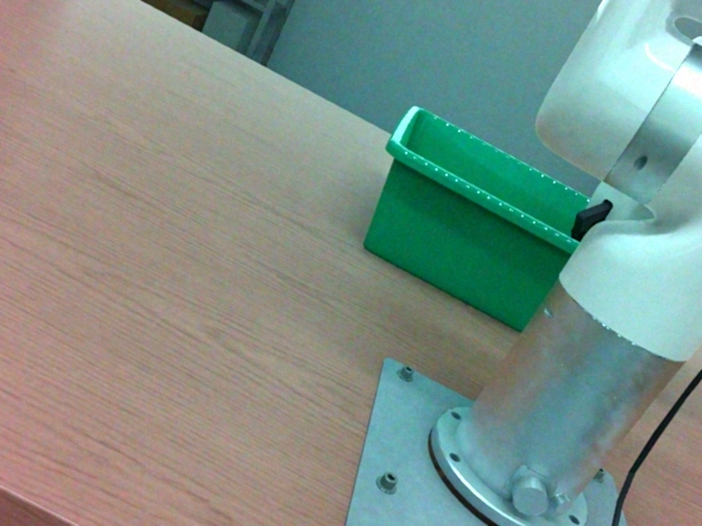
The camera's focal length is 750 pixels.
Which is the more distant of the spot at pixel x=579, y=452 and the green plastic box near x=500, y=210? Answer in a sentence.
Of the spot at pixel x=579, y=452 and the green plastic box near x=500, y=210, the more distant from the viewpoint is the green plastic box near x=500, y=210.
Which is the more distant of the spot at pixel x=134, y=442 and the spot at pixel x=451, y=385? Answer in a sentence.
Of the spot at pixel x=134, y=442 and the spot at pixel x=451, y=385, the more distant from the viewpoint is the spot at pixel x=451, y=385.
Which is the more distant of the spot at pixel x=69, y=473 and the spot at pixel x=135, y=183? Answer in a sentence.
Of the spot at pixel x=69, y=473 and the spot at pixel x=135, y=183, the more distant from the viewpoint is the spot at pixel x=135, y=183.
